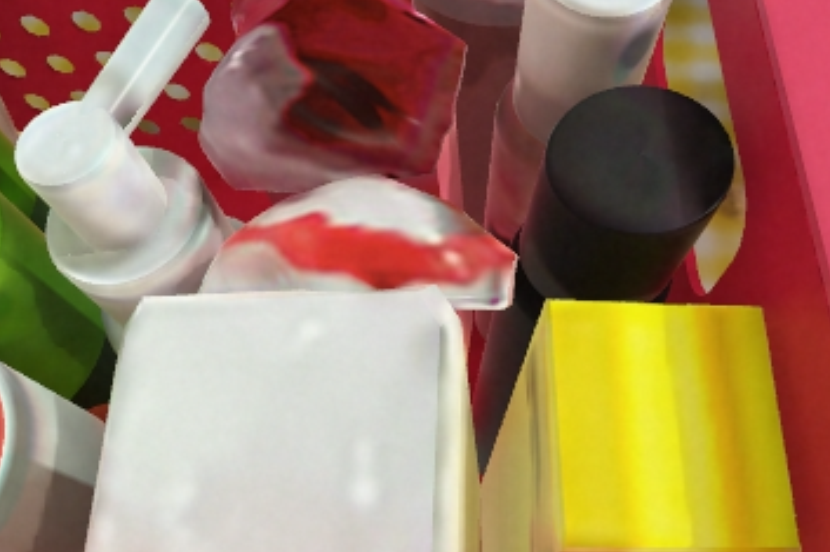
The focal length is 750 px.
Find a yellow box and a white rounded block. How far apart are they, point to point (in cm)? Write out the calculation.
Yellow box: pixel (643, 426), depth ≈ 9.2 cm
White rounded block: pixel (328, 421), depth ≈ 8.7 cm
Difference in the image plane ≈ 3.8 cm
Depth difference = 9.2 - 8.7 = 0.5 cm
Distance = sqrt(difference in the image plane^2 + depth difference^2) = sqrt(3.8^2 + 0.5^2) = 3.8 cm
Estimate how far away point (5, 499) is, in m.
0.10
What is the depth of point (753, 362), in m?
0.09
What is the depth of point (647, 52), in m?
0.12
